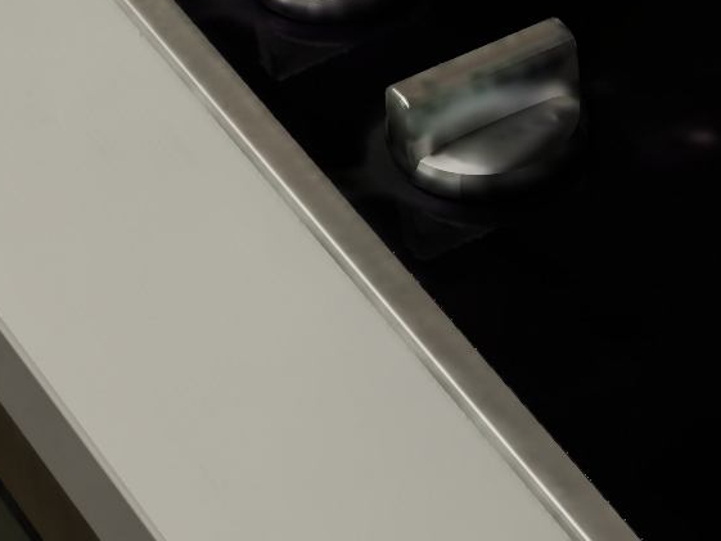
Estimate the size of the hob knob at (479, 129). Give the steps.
Physical size ≈ 4.4 cm
Endpoints: (394, 165), (580, 88)
Size in the image = sqrt((580 - 394)^2 + (165 - 88)^2) = 201 px
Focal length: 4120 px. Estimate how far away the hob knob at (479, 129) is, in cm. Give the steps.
Depth = focal length * physical size / size in the image = 4120 * 4.4 / 201 = 90.2 cm
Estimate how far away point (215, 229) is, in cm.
88.6
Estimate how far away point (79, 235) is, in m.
0.890
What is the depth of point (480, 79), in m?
0.873
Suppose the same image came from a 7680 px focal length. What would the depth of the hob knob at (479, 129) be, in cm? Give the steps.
Depth = focal length * physical size / size in the image = 7680 * 4.4 / 201 = 168.1 cm
